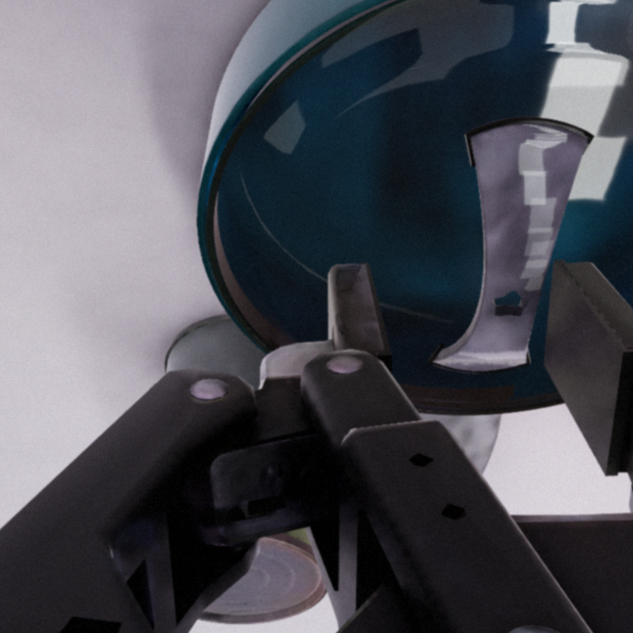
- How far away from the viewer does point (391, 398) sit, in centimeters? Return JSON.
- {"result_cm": 11.8}
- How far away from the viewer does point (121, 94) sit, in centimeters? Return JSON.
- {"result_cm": 18.8}
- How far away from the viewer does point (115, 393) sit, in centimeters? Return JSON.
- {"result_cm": 26.3}
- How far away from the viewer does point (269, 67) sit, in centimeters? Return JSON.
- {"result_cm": 14.9}
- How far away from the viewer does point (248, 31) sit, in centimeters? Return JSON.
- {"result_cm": 16.9}
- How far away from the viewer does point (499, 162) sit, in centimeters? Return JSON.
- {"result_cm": 15.4}
